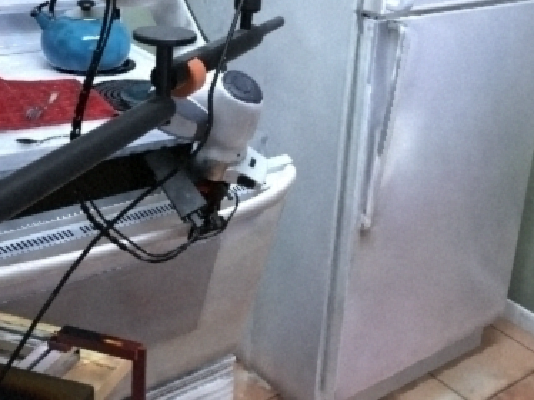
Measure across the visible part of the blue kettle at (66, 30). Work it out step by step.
Actual span ≈ 12.5 cm
Edges: (40, 42), (90, 20)
Apparent span = sqrt((90 - 40)^2 + (42 - 20)^2) = 55 px
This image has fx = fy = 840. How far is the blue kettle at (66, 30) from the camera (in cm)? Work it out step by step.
Distance = focal length * actual span / apparent span = 840 * 12.5 / 55 = 190.9 cm
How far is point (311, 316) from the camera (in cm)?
211.0
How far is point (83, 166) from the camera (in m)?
0.657
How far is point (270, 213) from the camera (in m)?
1.736
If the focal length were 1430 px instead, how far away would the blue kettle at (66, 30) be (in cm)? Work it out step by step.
Distance = focal length * actual span / apparent span = 1430 * 12.5 / 55 = 325.0 cm
